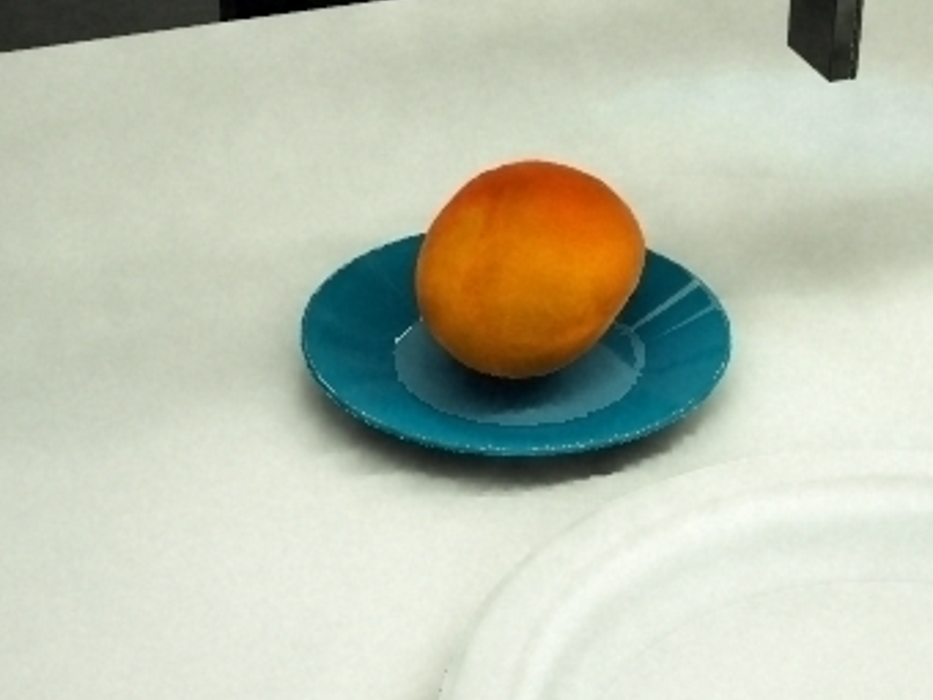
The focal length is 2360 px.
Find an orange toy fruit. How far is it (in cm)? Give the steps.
Location: (547, 270)
Endpoints: (444, 348), (606, 187)
Span in pixels = √((606 − 444)² + (348 − 187)²) = 228 px
Physical span ≈ 5.1 cm
Depth = focal length × physical span ÷ span in pixels = 2360 × 5.1 ÷ 228 = 52.8 cm
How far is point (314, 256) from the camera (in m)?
0.584
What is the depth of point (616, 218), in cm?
52.7
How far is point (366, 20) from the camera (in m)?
0.708
